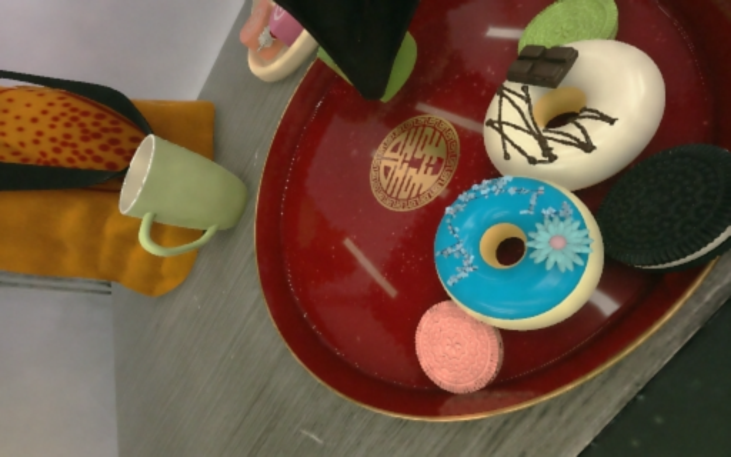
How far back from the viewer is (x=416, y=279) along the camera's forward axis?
18.8 centimetres

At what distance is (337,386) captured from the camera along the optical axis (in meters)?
0.178

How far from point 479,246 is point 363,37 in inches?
4.75

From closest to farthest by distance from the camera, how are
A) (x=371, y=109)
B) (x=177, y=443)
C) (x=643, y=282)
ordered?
(x=643, y=282) < (x=371, y=109) < (x=177, y=443)

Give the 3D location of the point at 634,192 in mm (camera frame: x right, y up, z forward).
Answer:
(104, 14, 119)

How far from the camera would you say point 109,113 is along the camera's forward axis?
1.165 feet

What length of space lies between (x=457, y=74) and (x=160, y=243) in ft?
1.268

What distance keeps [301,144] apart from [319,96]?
0.050 m

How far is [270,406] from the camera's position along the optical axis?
0.247m

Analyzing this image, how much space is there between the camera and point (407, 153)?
0.714 ft

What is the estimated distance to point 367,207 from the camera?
22.9 cm

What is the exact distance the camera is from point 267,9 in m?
0.365

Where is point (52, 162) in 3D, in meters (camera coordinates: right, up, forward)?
(-0.314, 0.066, 0.308)

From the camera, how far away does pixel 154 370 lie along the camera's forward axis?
40.1cm

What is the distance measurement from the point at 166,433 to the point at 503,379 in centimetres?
38.1

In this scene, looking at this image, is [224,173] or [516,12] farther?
[224,173]

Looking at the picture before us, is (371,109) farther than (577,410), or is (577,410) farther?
(371,109)
